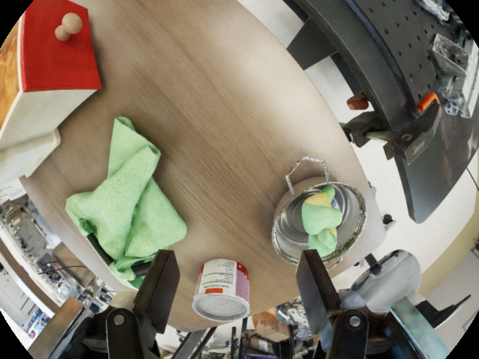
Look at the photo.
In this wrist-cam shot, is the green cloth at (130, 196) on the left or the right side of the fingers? left
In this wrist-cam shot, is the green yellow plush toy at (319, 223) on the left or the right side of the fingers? right
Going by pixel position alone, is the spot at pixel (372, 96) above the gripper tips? yep
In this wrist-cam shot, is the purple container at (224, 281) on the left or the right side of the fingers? left
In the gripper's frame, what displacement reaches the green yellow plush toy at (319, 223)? right 2.6 in, down 0.5 in and forward 1.8 in
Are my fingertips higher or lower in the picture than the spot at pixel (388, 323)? higher
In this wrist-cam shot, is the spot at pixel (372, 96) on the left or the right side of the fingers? right
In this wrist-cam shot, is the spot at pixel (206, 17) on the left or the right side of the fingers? left
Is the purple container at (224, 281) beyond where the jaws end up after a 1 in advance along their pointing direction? yep
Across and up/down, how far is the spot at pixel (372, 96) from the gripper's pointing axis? right 5.3 in and up 3.9 in
